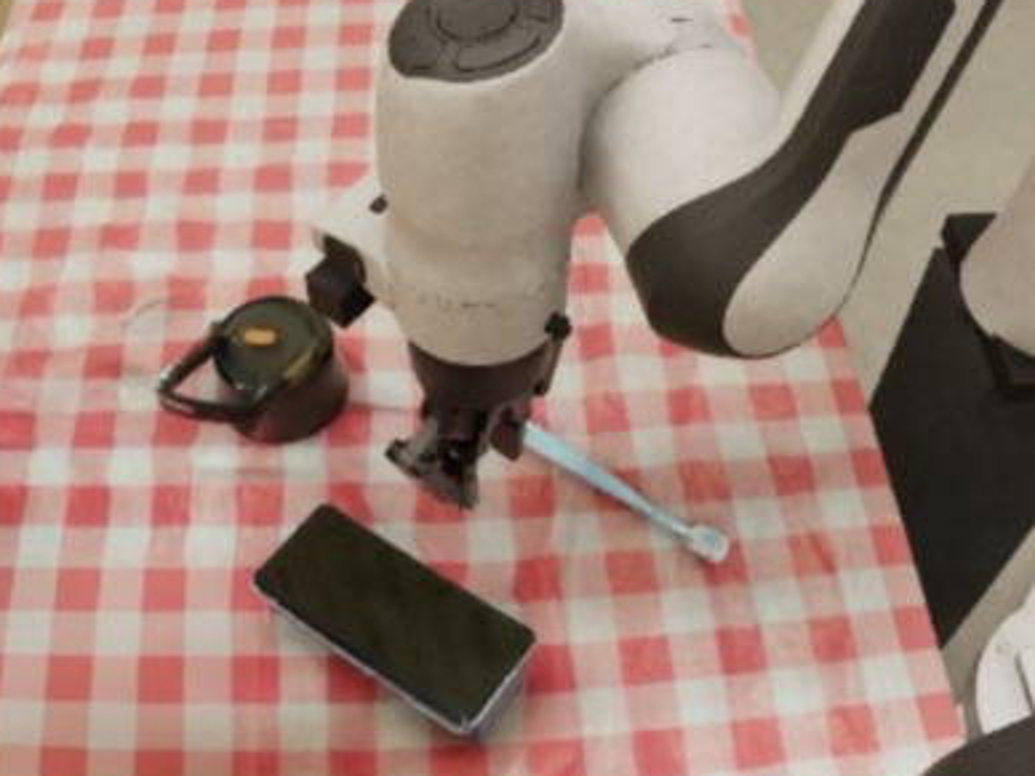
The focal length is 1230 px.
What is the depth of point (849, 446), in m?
0.850
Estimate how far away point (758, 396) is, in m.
0.871
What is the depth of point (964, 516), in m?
1.063
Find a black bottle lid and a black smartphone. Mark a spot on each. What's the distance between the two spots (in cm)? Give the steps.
Black bottle lid: pixel (284, 377), depth ≈ 76.2 cm
Black smartphone: pixel (430, 628), depth ≈ 66.8 cm
Offset across the image ≈ 17.3 cm
Depth offset = 76.2 - 66.8 = 9.4 cm
Total distance = √(offset across the image² + depth offset²) = √(17.3² + 9.4²) = 19.7 cm
